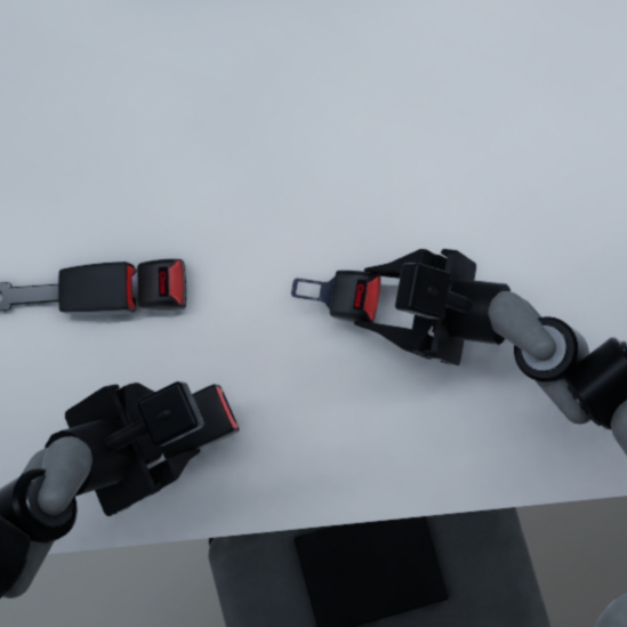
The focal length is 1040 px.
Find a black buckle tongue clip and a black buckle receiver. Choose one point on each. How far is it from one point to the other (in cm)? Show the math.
Black buckle tongue clip: at (356, 287), depth ≈ 100.7 cm
Black buckle receiver: at (71, 291), depth ≈ 103.3 cm
Gap in the image plane ≈ 28.5 cm
Depth gap = 103.3 - 100.7 = 2.6 cm
Distance = √(gap in the image plane² + depth gap²) = √(28.5² + 2.6²) = 28.6 cm
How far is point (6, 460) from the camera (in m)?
1.04
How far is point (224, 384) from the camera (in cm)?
104.4
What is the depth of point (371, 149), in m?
1.08
